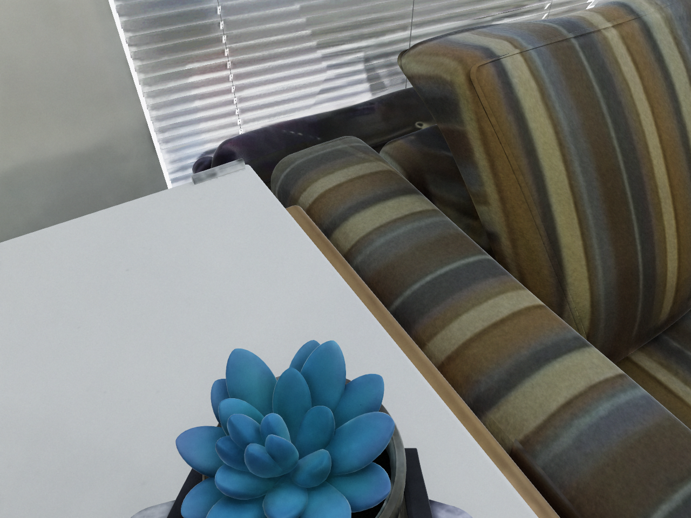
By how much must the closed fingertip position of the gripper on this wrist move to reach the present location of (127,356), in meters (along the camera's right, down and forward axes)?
(-0.114, -0.016, 0.113)

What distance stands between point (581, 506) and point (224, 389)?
0.234m

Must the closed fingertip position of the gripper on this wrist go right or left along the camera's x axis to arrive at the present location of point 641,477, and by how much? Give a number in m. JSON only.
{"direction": "right", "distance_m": 0.181}

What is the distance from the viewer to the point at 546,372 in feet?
1.089

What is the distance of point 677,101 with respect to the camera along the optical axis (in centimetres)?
51.5

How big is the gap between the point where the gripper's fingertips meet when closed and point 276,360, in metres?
0.114

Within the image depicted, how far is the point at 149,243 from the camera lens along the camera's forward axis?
356mm

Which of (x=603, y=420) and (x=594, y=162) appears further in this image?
(x=594, y=162)

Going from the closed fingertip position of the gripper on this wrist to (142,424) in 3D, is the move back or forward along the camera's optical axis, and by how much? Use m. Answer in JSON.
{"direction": "forward", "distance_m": 0.083}

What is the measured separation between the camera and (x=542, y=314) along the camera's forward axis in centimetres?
36.8

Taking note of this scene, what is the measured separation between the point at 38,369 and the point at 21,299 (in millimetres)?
64

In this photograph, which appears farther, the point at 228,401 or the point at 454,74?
the point at 454,74

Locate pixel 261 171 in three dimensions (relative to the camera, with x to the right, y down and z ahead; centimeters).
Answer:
(-13.5, -14.0, 79.2)

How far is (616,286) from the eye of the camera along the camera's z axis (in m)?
0.493

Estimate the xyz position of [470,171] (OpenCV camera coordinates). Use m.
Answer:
(0.116, -0.081, 0.459)

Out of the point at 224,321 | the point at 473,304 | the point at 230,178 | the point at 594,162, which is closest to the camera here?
the point at 224,321

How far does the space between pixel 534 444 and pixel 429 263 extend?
0.158 m

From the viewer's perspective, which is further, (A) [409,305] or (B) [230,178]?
(B) [230,178]

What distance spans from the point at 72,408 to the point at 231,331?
9.2 cm

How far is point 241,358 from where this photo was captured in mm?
148

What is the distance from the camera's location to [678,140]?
515 millimetres

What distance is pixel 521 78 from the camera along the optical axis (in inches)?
17.02

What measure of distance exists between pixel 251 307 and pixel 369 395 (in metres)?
0.181

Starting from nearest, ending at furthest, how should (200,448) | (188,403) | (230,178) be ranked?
(200,448) < (188,403) < (230,178)

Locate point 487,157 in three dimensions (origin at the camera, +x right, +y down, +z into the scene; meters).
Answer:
(0.126, -0.090, 0.438)

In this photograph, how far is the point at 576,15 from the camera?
501 mm

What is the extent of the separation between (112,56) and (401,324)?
1.866 feet
